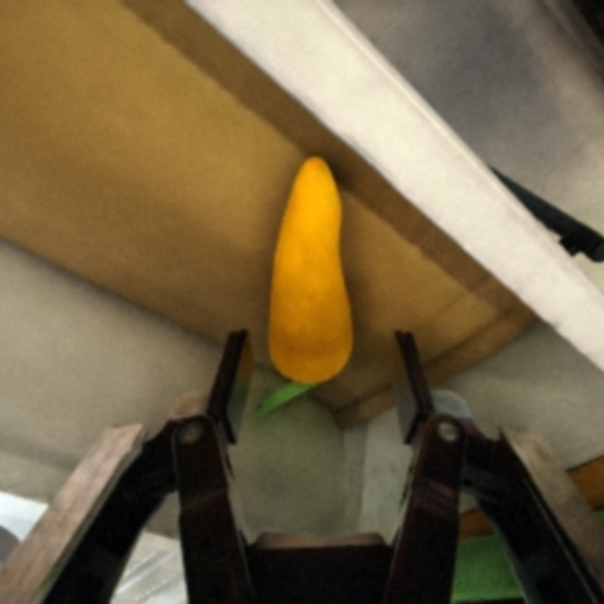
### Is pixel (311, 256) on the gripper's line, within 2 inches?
Yes.

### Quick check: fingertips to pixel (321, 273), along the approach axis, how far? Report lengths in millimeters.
8 millimeters more.

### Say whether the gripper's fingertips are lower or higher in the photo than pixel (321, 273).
In the photo, the gripper's fingertips appear lower than pixel (321, 273).

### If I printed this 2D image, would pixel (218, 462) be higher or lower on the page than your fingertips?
Pixel (218, 462) is lower in the 2D image.

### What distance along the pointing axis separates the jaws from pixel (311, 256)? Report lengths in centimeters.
Something like 0.8 centimeters.

